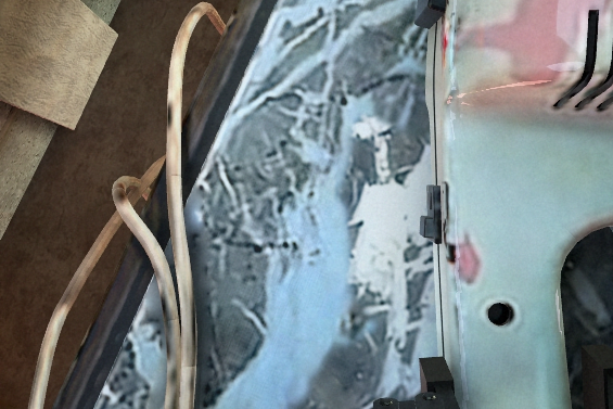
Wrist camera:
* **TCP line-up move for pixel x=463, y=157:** 14 mm left and 62 mm up
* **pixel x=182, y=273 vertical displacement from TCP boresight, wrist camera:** 17 mm up
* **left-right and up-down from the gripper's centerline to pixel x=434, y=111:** 20 mm left and 74 mm up
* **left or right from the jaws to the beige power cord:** Left
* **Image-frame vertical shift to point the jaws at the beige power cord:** Down
